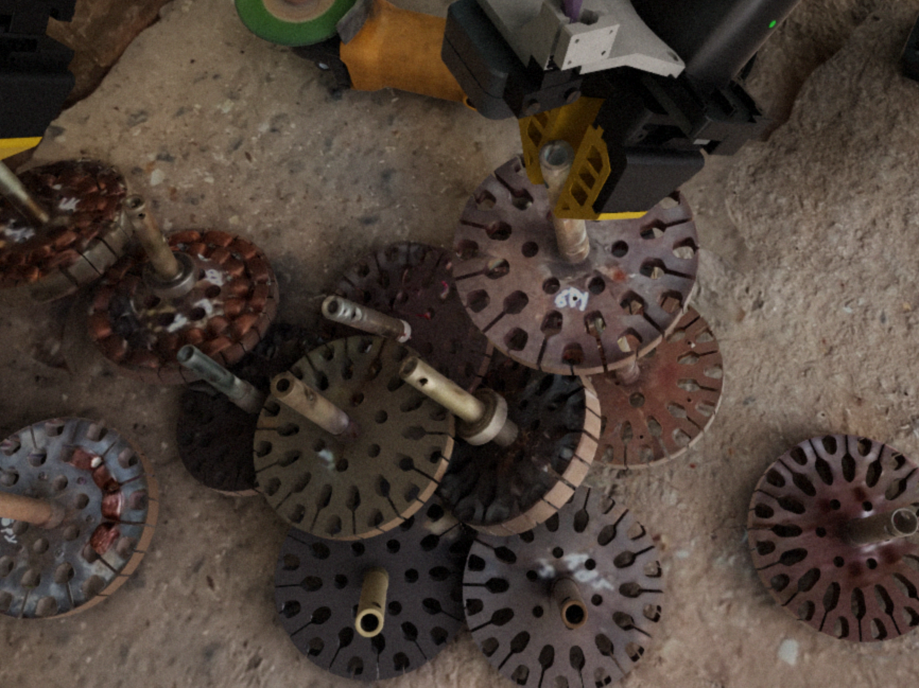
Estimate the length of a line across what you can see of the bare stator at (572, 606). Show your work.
Actual size ≈ 11.1 cm
Edge pixels: (532, 533), (613, 682)
Size in pixels = √((613 − 532)² + (682 − 533)²) = 170 px
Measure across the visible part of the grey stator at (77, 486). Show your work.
Actual size ≈ 13.6 cm
Edge pixels: (77, 417), (77, 612)
Size in pixels = 612 − 417 = 195 px
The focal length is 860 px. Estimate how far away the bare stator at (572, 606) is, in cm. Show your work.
Depth = focal length × actual size / size in pixels = 860 × 11.1 / 170 = 56.2 cm
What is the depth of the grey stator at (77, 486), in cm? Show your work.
Depth = focal length × actual size / size in pixels = 860 × 13.6 / 195 = 60.0 cm
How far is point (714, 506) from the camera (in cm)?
63.2
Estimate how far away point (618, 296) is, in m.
0.468
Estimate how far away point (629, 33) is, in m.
0.317
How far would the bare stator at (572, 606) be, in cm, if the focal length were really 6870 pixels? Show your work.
Depth = focal length × actual size / size in pixels = 6870 × 11.1 / 170 = 448.6 cm
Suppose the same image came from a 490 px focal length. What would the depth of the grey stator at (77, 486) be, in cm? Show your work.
Depth = focal length × actual size / size in pixels = 490 × 13.6 / 195 = 34.2 cm
